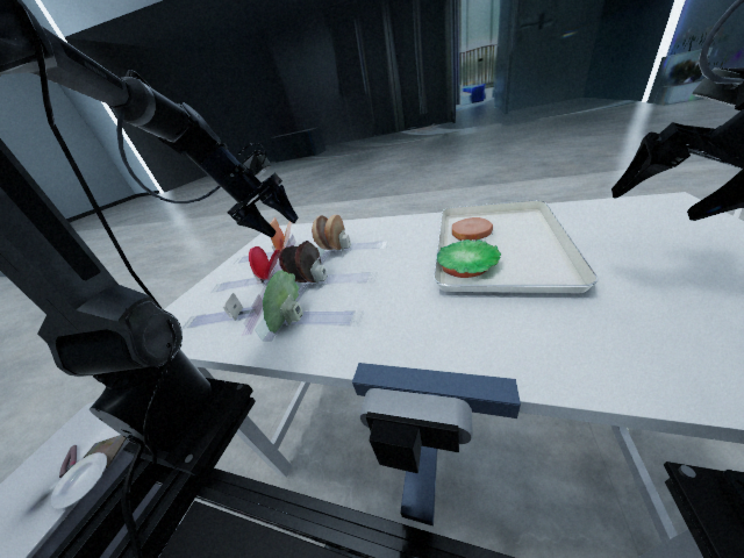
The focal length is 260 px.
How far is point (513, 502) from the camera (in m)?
0.787
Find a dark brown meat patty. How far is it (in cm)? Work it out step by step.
Position in the image: (310, 251)
Edge pixels: (308, 240), (308, 282)
Apparent span = 282 - 240 = 42 px
True span ~ 9.1 cm
Depth = focal length * true span / apparent span = 260 * 9.1 / 42 = 56.3 cm
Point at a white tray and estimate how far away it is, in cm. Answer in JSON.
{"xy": [526, 223], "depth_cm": 63.1}
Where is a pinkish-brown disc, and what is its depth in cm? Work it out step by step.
Position in the image: (474, 224)
Edge pixels: (451, 229), (492, 229)
Apparent span = 492 - 451 = 41 px
True span ~ 9.4 cm
Depth = focal length * true span / apparent span = 260 * 9.4 / 41 = 59.6 cm
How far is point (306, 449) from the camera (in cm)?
102.8
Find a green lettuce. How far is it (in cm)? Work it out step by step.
Position in the image: (458, 252)
Edge pixels: (437, 256), (499, 256)
Apparent span = 499 - 437 = 62 px
True span ~ 11.8 cm
Depth = focal length * true span / apparent span = 260 * 11.8 / 62 = 49.5 cm
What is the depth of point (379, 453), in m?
0.186
